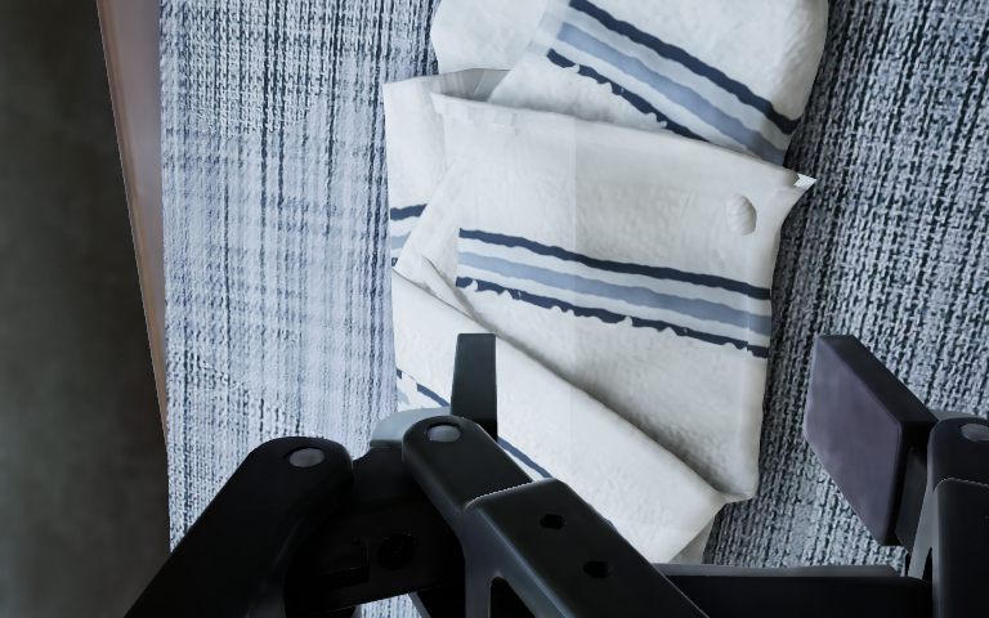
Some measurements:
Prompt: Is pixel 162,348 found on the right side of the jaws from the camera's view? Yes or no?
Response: No

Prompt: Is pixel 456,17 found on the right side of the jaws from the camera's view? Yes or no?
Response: No

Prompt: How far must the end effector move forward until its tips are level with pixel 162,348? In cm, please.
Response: ~12 cm

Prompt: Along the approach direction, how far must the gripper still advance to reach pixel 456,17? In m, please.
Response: ~0.09 m

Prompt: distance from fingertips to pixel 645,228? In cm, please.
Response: ~6 cm

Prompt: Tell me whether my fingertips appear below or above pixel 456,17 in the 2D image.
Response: Below

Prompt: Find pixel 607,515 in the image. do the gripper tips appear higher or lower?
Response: Higher

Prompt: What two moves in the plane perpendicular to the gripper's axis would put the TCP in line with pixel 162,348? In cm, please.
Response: Left by 14 cm; down by 5 cm

